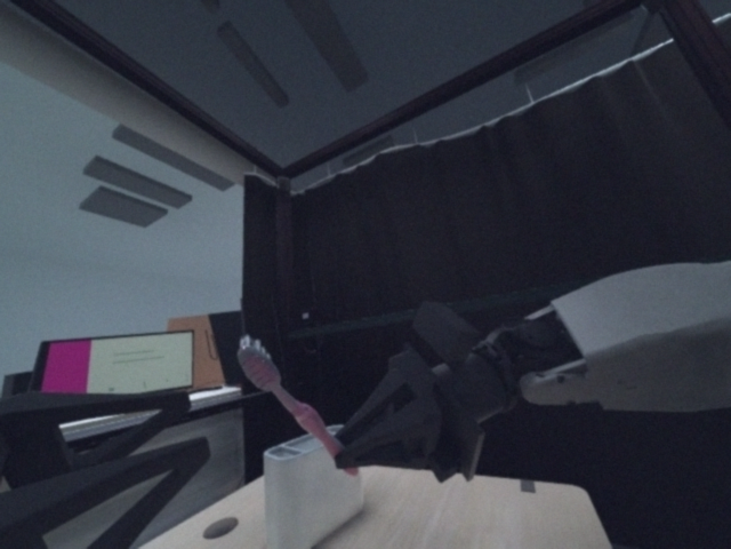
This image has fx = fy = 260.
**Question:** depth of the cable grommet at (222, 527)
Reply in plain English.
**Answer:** The distance between the camera and the cable grommet at (222, 527) comes out to 0.403 m.

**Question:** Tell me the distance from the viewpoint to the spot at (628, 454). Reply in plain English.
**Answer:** Measured from the camera, the spot at (628, 454) is 1.062 m away.

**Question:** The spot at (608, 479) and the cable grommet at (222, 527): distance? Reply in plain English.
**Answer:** The real-world distance between the spot at (608, 479) and the cable grommet at (222, 527) is approximately 1.461 m.

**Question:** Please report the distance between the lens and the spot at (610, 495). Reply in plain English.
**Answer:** The distance between the camera and the spot at (610, 495) comes out to 1.058 m.

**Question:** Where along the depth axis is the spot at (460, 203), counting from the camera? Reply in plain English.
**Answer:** From the look of it, the spot at (460, 203) is 1.555 m from the camera.

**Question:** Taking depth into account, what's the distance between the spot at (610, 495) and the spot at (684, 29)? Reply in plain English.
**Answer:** The direct distance between the spot at (610, 495) and the spot at (684, 29) works out to 1.756 m.

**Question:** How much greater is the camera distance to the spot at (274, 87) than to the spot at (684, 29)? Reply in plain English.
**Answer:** Relative to the camera, the spot at (274, 87) is deeper than the spot at (684, 29) by 0.515 m.

